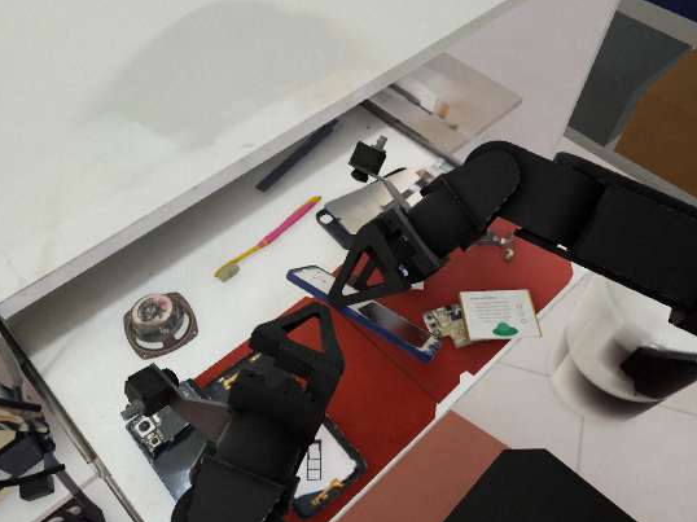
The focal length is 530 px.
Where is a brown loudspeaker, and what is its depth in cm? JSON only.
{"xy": [149, 324], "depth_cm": 58.1}
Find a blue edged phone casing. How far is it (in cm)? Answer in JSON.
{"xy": [424, 343], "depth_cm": 50.9}
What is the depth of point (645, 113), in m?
1.576
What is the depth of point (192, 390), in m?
0.550
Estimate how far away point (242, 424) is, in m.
0.363
